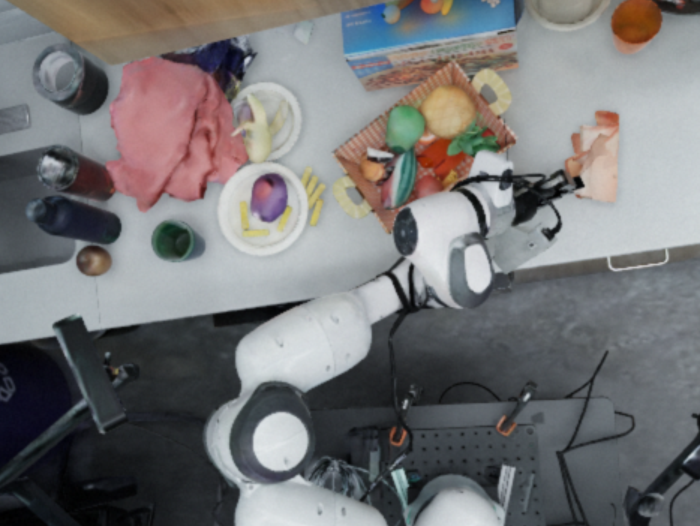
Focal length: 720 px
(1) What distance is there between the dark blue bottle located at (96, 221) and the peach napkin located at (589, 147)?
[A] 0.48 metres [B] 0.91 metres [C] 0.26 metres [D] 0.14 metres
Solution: [B] 0.91 metres
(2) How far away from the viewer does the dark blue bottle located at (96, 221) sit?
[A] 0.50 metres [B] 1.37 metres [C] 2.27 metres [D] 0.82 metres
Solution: [B] 1.37 metres
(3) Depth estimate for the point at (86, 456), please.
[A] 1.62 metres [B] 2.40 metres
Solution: [B] 2.40 metres
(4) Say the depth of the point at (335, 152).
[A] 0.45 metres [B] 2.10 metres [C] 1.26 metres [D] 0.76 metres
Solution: [C] 1.26 metres
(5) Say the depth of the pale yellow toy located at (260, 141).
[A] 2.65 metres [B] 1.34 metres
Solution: [B] 1.34 metres
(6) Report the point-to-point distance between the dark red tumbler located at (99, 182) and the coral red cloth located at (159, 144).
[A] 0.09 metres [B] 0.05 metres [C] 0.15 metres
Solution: [C] 0.15 metres
